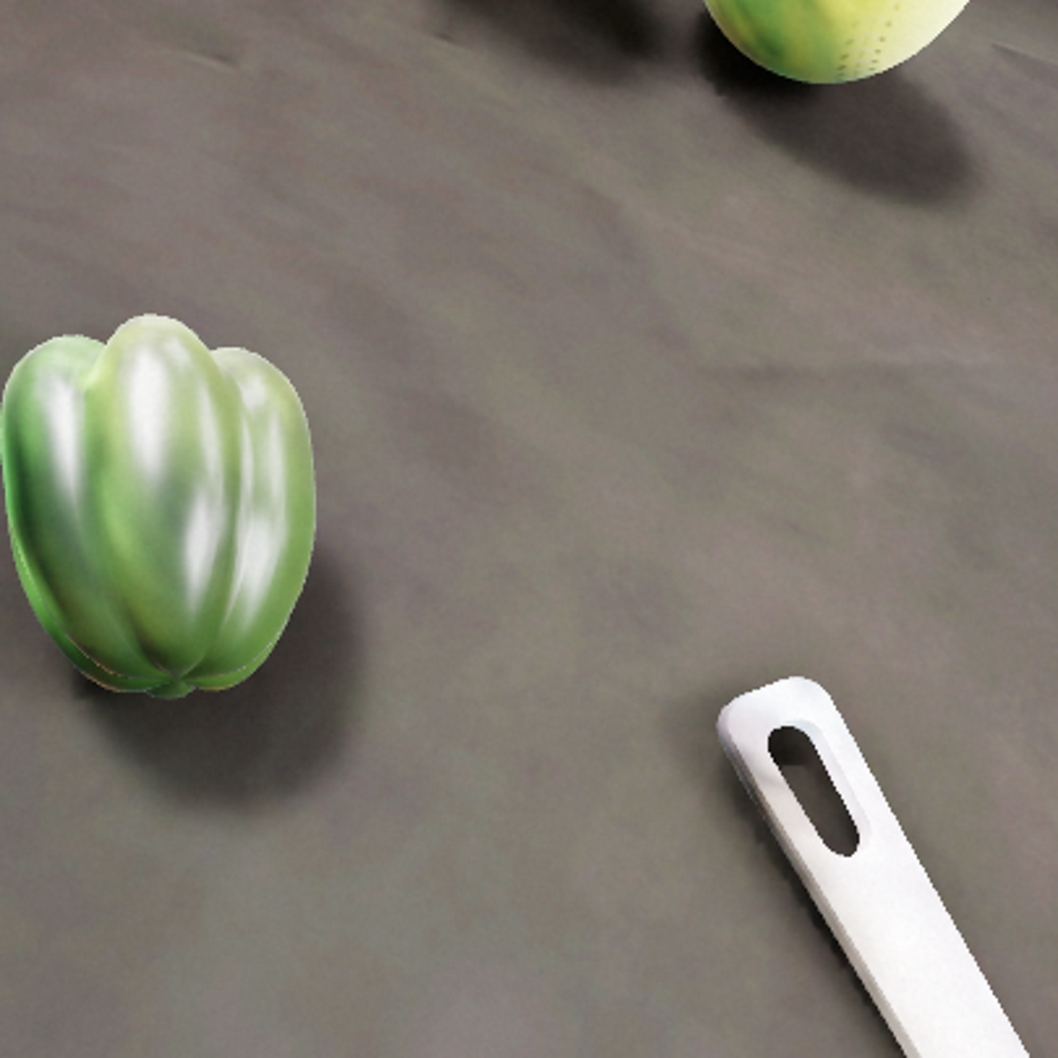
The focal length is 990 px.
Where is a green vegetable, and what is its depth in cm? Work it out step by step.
Position in the image: (202, 484)
Edges: (143, 316), (181, 697)
Size in pixels = √((181 − 143)² + (697 − 316)²) = 383 px
Actual size ≈ 5.4 cm
Depth = focal length × actual size / size in pixels = 990 × 5.4 / 383 = 14.0 cm
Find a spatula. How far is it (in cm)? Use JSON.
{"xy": [876, 913], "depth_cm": 17.4}
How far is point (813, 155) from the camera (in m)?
0.311
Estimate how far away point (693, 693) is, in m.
0.194
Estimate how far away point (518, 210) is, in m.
0.252
